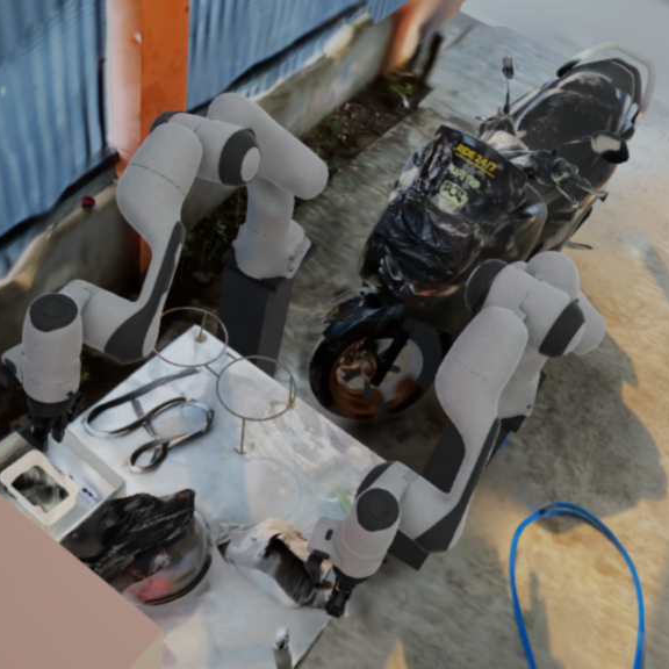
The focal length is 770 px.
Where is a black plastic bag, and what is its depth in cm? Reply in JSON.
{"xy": [401, 241], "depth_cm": 220.1}
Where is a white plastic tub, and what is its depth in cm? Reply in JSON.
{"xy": [14, 472], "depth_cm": 146.4}
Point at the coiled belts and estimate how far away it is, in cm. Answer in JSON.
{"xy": [142, 448], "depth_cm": 158.7}
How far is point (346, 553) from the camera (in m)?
1.281
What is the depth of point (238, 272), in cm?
199.3
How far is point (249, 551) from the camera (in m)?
1.433
